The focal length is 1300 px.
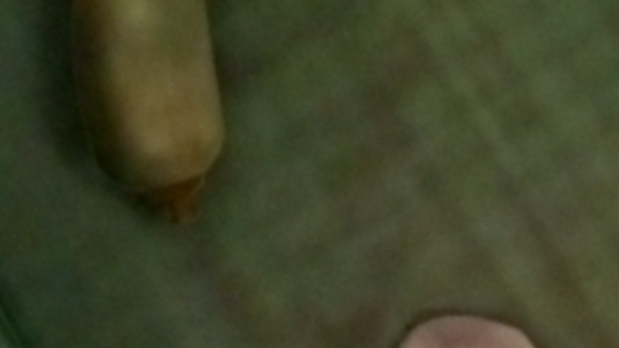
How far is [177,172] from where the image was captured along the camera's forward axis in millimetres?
290

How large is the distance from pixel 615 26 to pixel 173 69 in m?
0.13

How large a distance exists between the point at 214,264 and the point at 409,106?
65mm

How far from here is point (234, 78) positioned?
0.32 m

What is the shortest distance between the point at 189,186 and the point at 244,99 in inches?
1.41

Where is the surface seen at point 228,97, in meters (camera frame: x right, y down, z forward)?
(-0.020, -0.019, 0.322)

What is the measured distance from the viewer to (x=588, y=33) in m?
0.34

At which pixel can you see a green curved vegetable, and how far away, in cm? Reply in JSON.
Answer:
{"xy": [145, 33], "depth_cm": 28.7}

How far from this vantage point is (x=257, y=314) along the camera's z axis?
31.3cm

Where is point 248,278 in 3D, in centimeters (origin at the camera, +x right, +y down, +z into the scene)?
(-1.5, 2.5, 31.4)

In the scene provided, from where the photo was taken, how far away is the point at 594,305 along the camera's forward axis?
1.085 ft

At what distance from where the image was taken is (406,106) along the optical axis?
331 millimetres

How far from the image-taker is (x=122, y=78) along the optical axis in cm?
28.6

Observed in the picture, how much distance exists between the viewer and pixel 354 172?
325 millimetres

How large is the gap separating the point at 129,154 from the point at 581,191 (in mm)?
120
